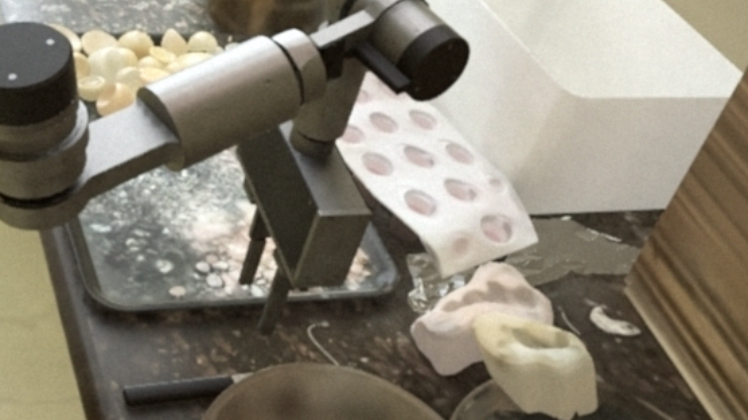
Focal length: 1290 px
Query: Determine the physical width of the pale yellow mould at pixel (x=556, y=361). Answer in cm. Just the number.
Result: 10.8
